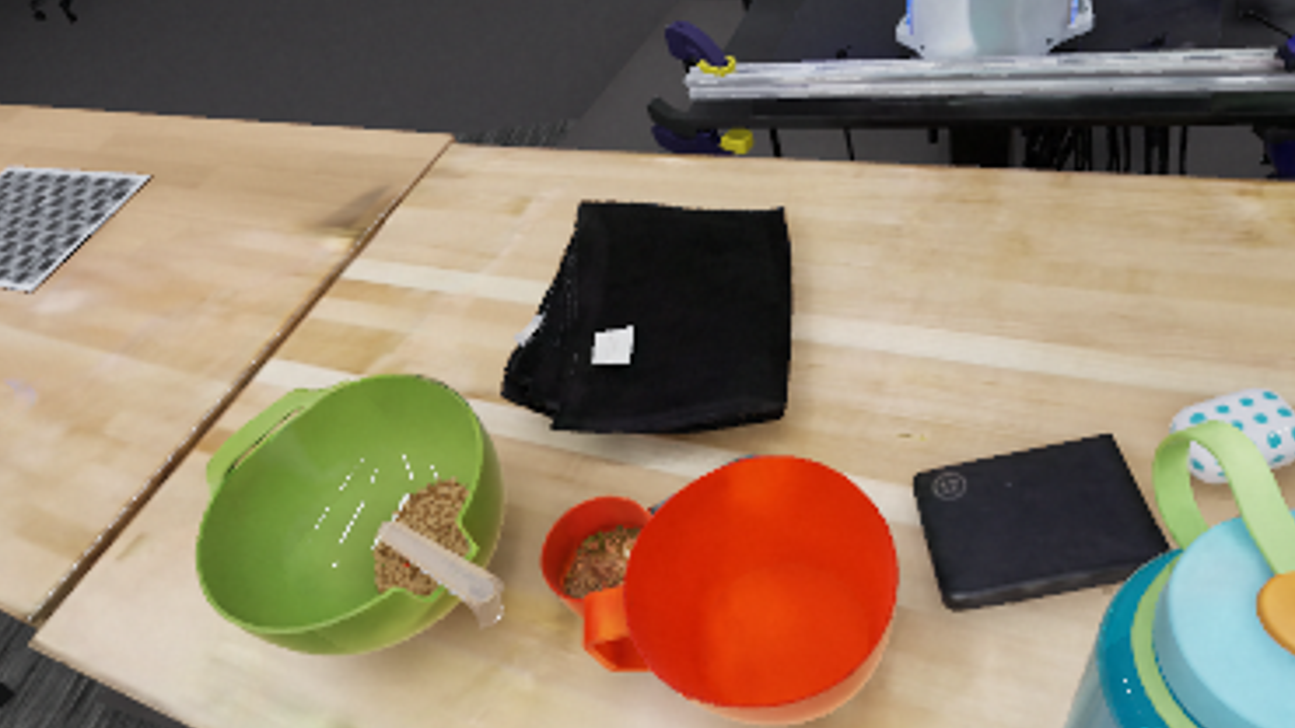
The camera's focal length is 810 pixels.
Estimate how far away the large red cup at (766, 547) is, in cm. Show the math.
Physical size ~ 14.3 cm
Edges: (700, 706), (803, 459)
Size in the image = sqrt((803 - 700)**2 + (706 - 459)**2) = 268 px
Distance = focal length * physical size / size in the image = 810 * 14.3 / 268 = 43.2 cm
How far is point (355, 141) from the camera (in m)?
0.923
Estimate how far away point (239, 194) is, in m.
0.916
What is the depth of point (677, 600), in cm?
46.4
